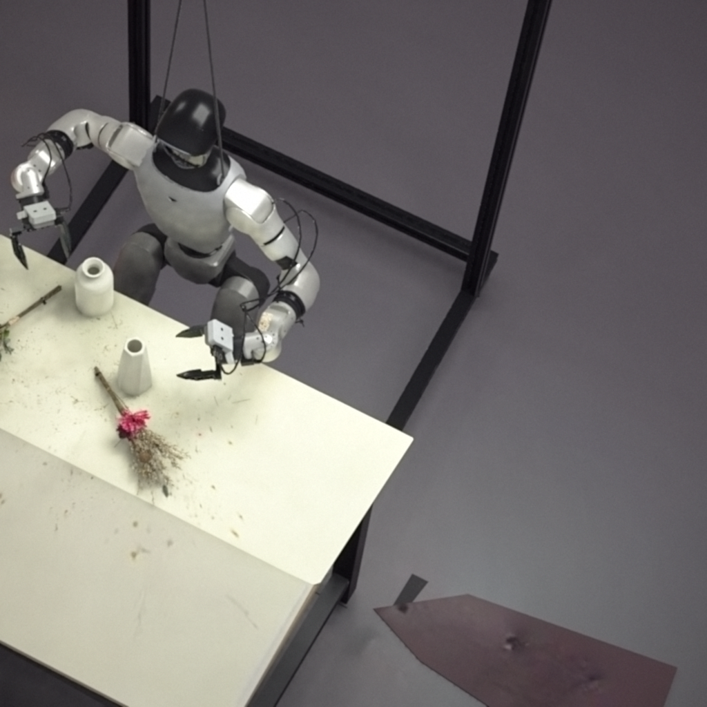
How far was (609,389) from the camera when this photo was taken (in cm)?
559.1

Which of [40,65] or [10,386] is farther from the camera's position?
[40,65]

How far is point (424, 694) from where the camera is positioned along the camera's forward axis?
5.170 metres

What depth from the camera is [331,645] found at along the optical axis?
5210 mm

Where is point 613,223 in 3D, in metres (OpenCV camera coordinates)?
(0.664, -0.333, 5.826)

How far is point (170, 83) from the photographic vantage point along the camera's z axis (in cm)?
592.9

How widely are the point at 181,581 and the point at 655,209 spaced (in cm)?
199.5

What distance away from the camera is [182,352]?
465.1 centimetres

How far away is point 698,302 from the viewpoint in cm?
573.2

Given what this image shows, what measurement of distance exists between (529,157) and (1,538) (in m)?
2.059

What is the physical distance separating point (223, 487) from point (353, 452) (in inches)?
10.75

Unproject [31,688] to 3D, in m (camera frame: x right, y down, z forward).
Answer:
(-0.721, 0.749, 5.105)

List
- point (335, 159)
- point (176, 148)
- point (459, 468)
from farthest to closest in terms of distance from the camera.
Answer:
point (335, 159)
point (459, 468)
point (176, 148)

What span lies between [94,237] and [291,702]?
1.308 m

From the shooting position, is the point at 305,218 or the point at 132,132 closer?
the point at 132,132

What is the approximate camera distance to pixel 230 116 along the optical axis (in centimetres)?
589.4

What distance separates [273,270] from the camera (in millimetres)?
5679
